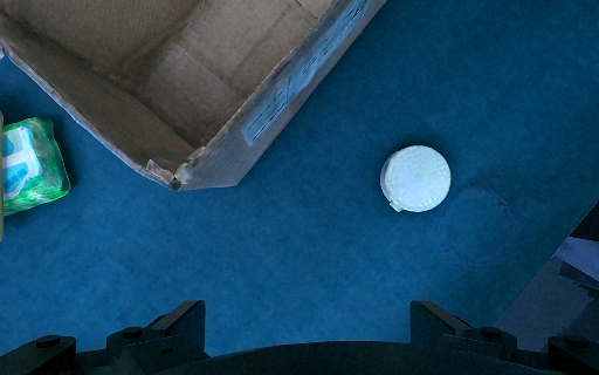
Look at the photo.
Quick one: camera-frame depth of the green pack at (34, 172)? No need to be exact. 0.30 m.
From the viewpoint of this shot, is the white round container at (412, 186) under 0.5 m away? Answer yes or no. Yes.
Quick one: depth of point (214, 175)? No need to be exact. 0.22 m.
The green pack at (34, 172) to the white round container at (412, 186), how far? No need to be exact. 0.31 m.
